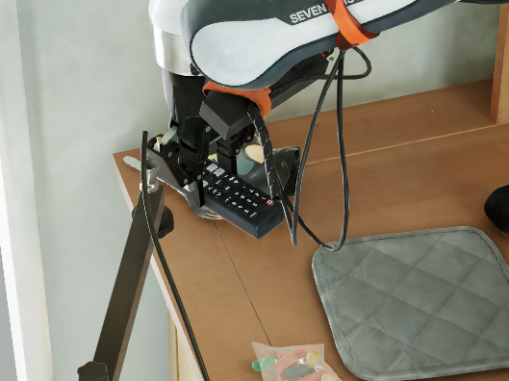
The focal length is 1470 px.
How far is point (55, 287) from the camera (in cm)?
192.3
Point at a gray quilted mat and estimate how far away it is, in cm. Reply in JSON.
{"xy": [408, 325], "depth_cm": 154.1}
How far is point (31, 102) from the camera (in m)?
1.717
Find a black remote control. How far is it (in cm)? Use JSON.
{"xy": [259, 215], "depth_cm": 146.6}
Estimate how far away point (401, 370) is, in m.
1.497
